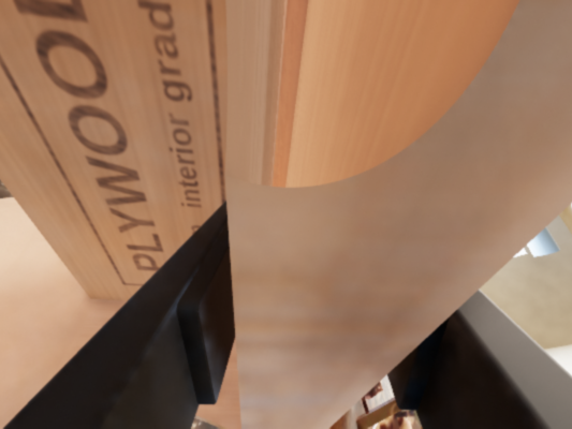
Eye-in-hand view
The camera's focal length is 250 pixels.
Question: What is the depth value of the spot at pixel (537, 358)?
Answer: 2.6 cm

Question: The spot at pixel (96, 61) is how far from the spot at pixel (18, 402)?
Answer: 37.3 cm

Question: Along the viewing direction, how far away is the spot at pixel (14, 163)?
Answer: 23.6 cm

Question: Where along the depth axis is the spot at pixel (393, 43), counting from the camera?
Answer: 5.3 cm

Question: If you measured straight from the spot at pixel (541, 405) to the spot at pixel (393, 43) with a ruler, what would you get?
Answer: 6.2 cm

